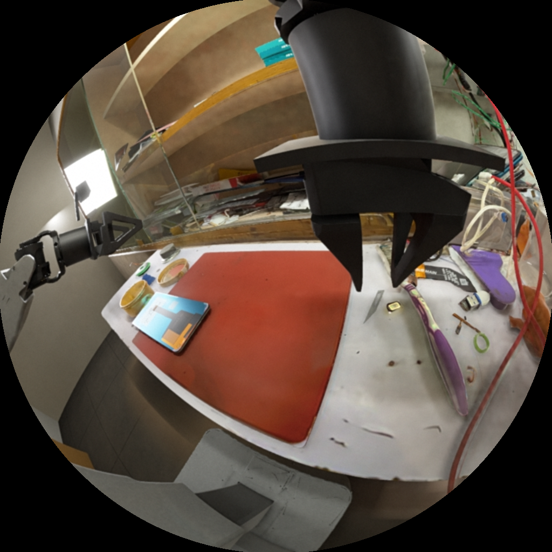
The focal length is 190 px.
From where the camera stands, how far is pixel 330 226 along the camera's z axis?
2.74 inches

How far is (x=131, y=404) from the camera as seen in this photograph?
79.8 cm

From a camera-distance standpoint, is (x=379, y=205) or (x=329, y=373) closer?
(x=379, y=205)

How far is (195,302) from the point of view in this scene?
21.4cm

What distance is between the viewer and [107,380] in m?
0.978

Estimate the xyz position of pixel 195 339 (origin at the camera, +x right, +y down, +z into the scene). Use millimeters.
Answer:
(-84, 66, 179)

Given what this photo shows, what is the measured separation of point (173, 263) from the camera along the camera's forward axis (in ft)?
1.084

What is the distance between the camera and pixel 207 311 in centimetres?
19.9

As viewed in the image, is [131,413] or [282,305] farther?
[131,413]

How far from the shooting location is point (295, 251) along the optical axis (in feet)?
0.798

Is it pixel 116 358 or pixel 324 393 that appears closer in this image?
pixel 324 393

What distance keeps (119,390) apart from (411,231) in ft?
5.709

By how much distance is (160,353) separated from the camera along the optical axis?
17.6cm

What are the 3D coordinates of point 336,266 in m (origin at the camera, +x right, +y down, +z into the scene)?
(0.066, -0.011, 0.200)

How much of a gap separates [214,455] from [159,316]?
541 mm

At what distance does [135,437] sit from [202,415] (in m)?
0.551

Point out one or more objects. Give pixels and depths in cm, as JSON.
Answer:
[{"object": "blue phone component", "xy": [177, 330], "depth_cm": 18.7}, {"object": "red mat", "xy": [271, 347], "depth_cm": 15.0}, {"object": "sliding glass pane", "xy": [89, 166], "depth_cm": 33.4}, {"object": "white cable", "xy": [481, 212], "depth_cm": 9.8}]

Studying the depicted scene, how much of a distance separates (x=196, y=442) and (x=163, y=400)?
1.135 ft
